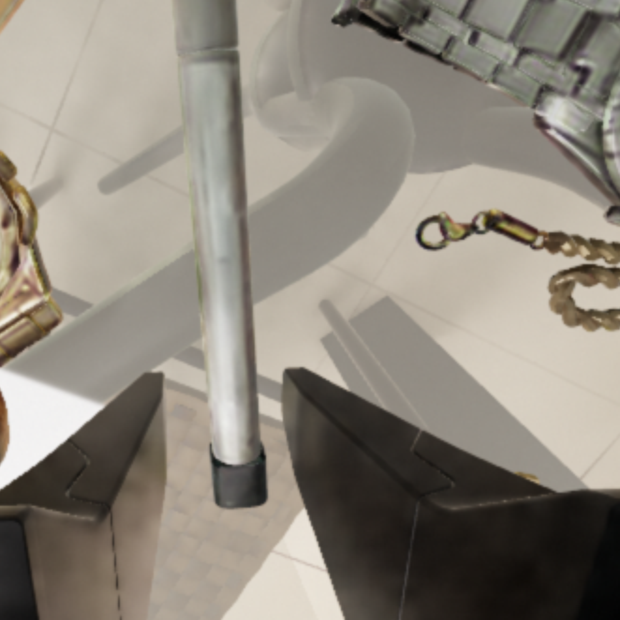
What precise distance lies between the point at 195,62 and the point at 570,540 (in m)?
0.096

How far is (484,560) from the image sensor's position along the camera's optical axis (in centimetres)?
5.4

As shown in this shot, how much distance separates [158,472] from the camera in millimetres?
87

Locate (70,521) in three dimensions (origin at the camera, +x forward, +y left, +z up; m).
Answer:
(0.042, 0.020, -0.018)

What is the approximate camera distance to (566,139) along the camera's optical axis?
12.4 cm

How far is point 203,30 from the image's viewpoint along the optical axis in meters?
0.101

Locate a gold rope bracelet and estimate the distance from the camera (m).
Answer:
[615, 251], 0.150 m

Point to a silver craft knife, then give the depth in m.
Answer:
(214,124), 0.108 m

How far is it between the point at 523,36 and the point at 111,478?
0.361ft

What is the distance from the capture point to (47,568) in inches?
1.45

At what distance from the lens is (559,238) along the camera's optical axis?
147 mm

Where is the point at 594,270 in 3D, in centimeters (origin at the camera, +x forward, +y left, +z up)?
(15.2, -6.2, 0.9)

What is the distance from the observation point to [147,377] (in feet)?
0.324

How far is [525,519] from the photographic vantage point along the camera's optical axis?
1.93 inches
